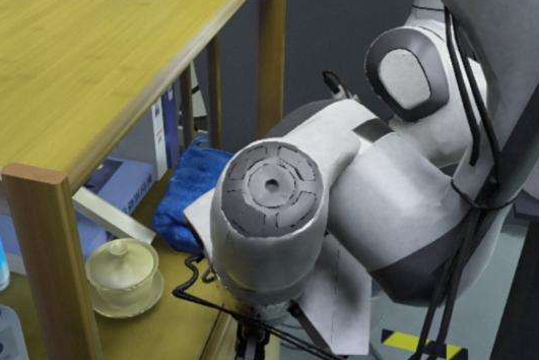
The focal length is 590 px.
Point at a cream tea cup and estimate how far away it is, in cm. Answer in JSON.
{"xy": [128, 293], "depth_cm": 73.1}
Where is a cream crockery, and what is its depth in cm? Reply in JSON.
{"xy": [108, 266], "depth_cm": 73.9}
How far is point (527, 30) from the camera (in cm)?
32.2
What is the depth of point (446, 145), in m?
0.680
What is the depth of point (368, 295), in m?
0.533
